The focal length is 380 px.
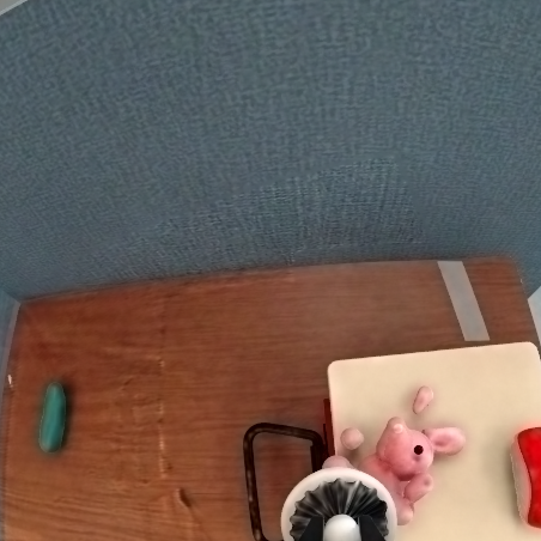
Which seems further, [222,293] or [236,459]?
[222,293]

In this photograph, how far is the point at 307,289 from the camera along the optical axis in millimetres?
367

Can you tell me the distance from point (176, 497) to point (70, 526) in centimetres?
12.7

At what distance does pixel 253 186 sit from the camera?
0.289 meters

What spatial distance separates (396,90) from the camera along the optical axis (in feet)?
0.690

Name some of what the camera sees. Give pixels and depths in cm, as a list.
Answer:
- drawer (320, 453): 24.2 cm
- teal toy cucumber (50, 415): 31.1 cm

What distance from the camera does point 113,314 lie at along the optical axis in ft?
1.257

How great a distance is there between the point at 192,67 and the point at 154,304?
0.248 meters

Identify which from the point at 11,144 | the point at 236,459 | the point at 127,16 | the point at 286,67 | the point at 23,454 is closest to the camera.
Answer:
the point at 127,16

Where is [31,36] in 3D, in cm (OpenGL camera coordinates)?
(-14.2, 14.0, -16.2)

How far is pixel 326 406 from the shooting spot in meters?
0.226

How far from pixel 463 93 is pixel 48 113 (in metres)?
0.269

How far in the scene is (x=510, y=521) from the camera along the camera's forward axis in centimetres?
15.3

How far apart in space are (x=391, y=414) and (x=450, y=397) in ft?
0.129

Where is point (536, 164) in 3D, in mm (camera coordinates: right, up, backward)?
(212, 98, -248)

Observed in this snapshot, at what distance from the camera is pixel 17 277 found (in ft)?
1.224

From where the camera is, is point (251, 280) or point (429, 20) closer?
point (429, 20)

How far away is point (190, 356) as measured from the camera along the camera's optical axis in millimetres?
347
